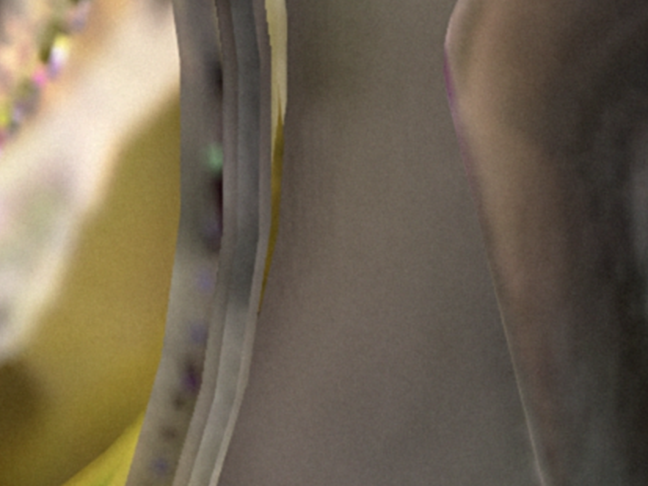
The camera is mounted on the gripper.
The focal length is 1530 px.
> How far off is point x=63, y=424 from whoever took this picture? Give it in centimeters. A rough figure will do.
12
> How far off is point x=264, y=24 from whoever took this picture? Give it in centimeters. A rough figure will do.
7
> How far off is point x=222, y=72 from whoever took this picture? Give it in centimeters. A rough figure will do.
7
